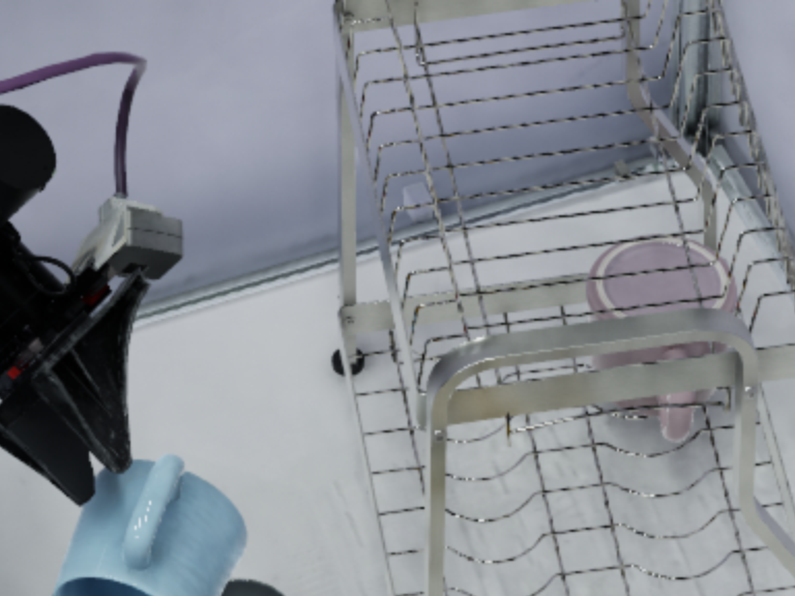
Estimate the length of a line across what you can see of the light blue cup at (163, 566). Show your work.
Actual size ≈ 9.8 cm
Edge pixels: (76, 523), (221, 595)
Size in pixels = √((221 − 76)² + (595 − 523)²) = 162 px
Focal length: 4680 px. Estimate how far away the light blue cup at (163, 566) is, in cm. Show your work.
Depth = focal length × actual size ÷ size in pixels = 4680 × 9.8 ÷ 162 = 283.1 cm
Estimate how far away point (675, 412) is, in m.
3.206
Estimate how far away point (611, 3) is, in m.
3.464
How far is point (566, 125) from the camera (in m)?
3.541
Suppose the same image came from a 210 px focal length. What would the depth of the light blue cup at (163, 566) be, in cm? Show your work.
Depth = focal length × actual size ÷ size in pixels = 210 × 9.8 ÷ 162 = 12.7 cm
